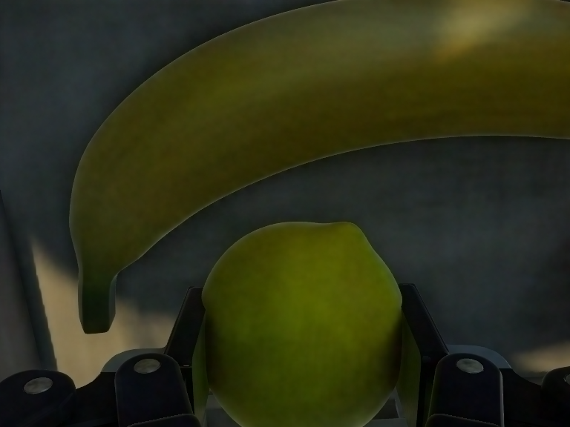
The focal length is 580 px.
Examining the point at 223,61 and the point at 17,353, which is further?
the point at 17,353

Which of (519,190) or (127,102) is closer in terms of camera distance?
(127,102)

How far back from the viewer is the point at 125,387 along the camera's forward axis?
10.3 cm

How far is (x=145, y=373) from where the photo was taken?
108mm

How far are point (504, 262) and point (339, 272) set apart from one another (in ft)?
0.25

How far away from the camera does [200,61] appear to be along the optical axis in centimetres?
13.8

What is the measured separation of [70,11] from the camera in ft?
0.53

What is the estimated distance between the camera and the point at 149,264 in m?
0.18

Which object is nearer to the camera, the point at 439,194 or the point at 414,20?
the point at 414,20

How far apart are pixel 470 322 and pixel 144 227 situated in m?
0.11

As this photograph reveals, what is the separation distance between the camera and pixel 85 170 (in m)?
0.15

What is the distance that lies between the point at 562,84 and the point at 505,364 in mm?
66

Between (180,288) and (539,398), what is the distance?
0.11 metres

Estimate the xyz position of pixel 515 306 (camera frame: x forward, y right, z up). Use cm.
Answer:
(18.5, 7.4, -3.0)

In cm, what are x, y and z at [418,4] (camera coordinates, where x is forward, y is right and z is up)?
(13.4, 3.1, 4.8)

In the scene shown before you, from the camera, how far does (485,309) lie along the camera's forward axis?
18.6 centimetres

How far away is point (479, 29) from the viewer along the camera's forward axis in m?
0.13
